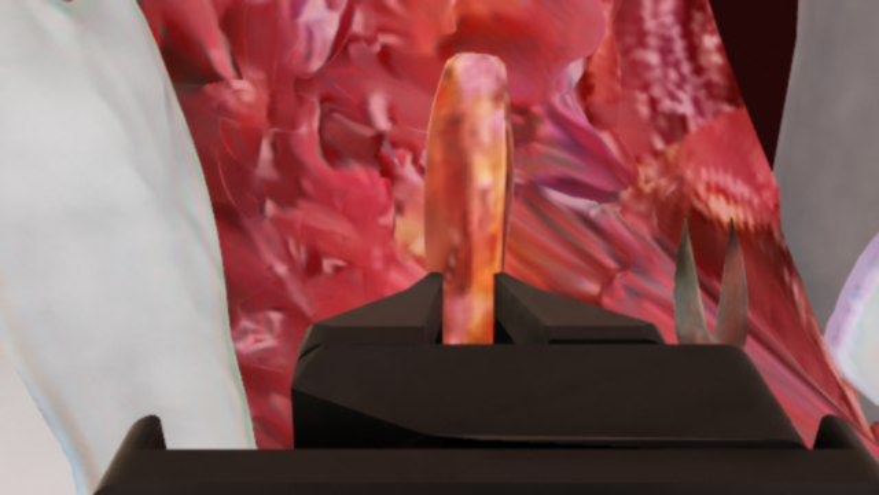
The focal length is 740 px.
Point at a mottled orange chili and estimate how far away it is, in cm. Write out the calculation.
Location: (455, 149)
Edge pixels: (424, 198), (512, 198)
Span in the image = 512 - 424 = 88 px
True span ~ 2.2 cm
Depth = focal length * true span / span in the image = 740 * 2.2 / 88 = 18.5 cm
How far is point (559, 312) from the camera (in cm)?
12.9
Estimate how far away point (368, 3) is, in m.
0.33
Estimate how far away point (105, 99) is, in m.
0.23
